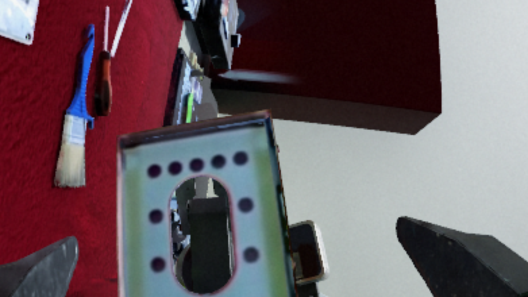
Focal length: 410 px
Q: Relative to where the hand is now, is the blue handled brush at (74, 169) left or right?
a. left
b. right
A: a. left
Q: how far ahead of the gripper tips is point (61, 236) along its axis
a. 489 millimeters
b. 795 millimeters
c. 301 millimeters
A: c. 301 millimeters
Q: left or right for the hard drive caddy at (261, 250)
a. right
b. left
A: a. right
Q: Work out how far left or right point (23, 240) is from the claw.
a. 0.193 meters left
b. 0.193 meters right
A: a. 0.193 meters left
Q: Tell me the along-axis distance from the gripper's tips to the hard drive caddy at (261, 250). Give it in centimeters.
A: 2.6 centimeters.
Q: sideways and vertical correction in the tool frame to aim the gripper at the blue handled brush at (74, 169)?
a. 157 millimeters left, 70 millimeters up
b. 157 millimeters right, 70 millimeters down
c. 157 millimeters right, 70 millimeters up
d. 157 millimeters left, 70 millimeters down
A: d. 157 millimeters left, 70 millimeters down
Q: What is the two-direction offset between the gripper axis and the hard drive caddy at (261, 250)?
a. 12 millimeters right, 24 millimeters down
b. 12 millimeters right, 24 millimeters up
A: a. 12 millimeters right, 24 millimeters down
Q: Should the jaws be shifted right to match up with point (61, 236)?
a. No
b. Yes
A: a. No
